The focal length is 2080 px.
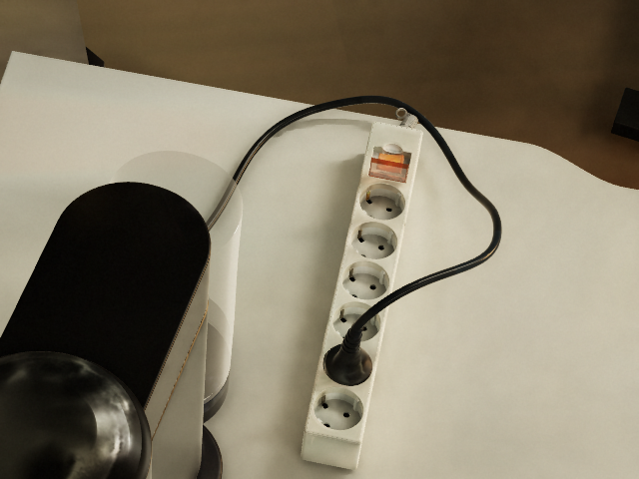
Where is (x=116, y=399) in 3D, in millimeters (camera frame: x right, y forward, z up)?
(-126, 1292, -100)

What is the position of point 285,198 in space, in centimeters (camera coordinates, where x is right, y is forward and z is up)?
(-3.0, 178.6, 3.6)

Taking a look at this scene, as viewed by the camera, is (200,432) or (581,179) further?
(581,179)

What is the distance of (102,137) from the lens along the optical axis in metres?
1.811

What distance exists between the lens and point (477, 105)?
112.15 inches

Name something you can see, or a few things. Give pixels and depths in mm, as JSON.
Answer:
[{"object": "white power strip", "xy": [341, 422], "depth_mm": 1627}, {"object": "black power cable", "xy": [492, 248], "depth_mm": 1647}]

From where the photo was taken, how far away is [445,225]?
1.782 m

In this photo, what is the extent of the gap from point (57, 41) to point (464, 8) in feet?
2.788

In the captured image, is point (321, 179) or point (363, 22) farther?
point (363, 22)

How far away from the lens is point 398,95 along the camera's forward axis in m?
2.848

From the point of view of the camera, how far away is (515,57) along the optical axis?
2907mm

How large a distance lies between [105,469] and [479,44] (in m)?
1.739

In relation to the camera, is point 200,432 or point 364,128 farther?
point 364,128

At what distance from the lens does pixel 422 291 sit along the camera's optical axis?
173.8 cm

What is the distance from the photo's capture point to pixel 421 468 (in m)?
1.636

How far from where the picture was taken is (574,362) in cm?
170.7

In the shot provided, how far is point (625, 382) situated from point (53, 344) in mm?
563

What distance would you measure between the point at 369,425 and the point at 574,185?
31.4cm
